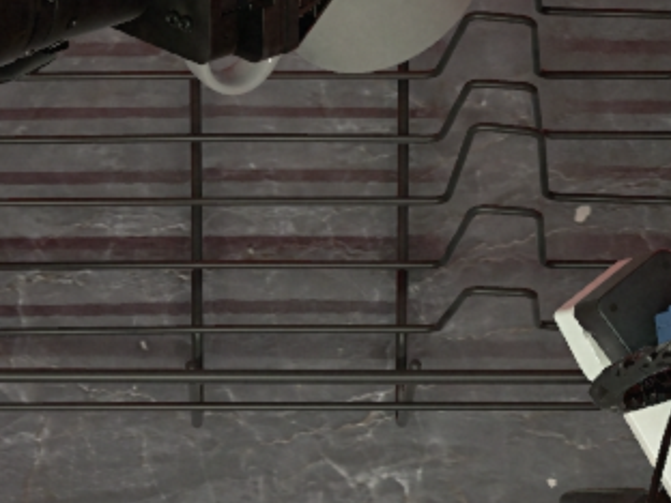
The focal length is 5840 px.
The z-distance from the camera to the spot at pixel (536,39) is 2.13 metres.
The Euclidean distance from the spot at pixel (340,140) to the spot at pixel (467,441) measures 0.12 metres.
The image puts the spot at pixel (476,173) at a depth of 2.18 metres.
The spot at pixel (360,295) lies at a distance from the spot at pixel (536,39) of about 0.12 metres.
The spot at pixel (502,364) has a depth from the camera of 2.16 metres.
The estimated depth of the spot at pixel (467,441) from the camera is 2.15 metres.
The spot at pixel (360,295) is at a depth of 2.17 metres.
